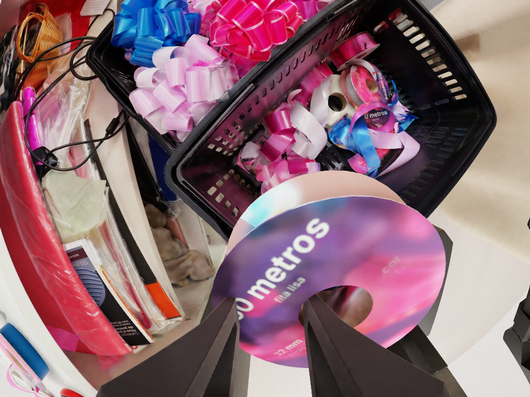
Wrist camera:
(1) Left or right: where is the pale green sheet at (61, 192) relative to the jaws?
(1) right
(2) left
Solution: (2) left
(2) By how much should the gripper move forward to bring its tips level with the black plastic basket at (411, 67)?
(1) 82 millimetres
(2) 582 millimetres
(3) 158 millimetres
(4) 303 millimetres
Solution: (4) 303 millimetres
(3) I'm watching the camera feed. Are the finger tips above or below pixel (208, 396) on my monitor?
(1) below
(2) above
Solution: (2) above
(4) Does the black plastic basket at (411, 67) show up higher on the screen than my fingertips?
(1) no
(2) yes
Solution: (2) yes
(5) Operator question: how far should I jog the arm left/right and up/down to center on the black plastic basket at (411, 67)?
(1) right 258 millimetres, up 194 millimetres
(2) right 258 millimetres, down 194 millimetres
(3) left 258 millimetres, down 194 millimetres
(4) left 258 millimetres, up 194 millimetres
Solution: (1) right 258 millimetres, up 194 millimetres
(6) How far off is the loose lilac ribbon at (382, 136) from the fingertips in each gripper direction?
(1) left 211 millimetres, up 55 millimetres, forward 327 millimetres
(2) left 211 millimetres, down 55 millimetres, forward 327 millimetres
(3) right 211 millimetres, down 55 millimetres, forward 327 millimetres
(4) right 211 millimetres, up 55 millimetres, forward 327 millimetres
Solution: (4) right 211 millimetres, up 55 millimetres, forward 327 millimetres
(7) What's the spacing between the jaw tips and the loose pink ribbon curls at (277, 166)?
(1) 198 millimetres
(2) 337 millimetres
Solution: (2) 337 millimetres
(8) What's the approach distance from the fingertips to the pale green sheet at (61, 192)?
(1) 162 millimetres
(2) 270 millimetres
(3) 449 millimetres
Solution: (1) 162 millimetres
